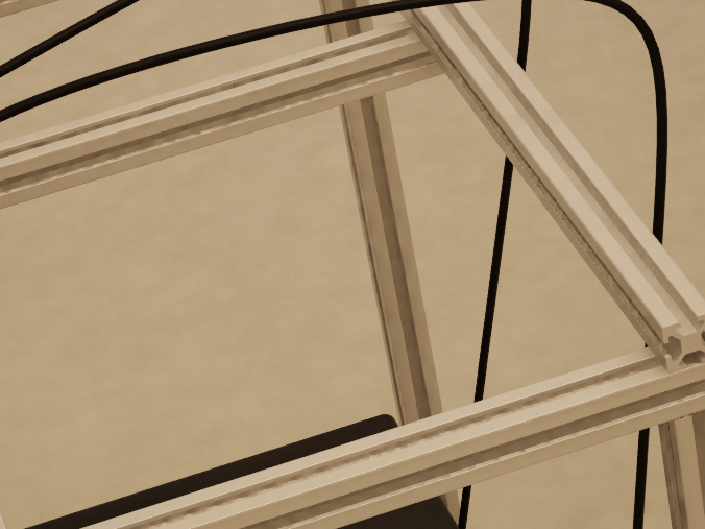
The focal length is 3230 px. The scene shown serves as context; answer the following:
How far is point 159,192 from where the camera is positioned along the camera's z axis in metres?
2.498

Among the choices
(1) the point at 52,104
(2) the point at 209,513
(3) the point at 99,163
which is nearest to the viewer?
(2) the point at 209,513

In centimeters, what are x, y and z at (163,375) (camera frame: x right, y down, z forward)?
(-13.4, 7.8, 228.9)

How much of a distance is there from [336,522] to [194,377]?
3.871 ft

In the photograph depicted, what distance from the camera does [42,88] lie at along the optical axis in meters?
2.666

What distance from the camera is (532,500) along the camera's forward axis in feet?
6.900

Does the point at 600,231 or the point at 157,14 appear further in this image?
the point at 157,14

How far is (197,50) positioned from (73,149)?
0.158 m

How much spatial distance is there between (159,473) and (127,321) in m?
0.193

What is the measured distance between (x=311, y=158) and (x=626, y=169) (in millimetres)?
251

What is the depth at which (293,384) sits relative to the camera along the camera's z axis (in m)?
2.254

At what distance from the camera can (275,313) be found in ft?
7.651

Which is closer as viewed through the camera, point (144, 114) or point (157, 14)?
point (144, 114)

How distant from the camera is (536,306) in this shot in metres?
2.287

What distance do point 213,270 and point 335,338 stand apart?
143 mm

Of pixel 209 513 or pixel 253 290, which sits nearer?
pixel 209 513

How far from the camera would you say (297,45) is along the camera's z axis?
8.716 feet

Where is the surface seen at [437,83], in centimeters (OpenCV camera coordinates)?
(6.7, -14.3, 256.8)

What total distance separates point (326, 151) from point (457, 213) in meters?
0.151

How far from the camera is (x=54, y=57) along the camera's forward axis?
2.706m

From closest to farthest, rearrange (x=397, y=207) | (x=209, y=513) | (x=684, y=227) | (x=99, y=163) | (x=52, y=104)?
(x=209, y=513) → (x=99, y=163) → (x=397, y=207) → (x=684, y=227) → (x=52, y=104)

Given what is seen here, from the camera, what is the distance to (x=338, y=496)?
1101mm

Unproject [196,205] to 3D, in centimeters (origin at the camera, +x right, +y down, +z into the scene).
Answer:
(-11.9, -4.6, 247.4)
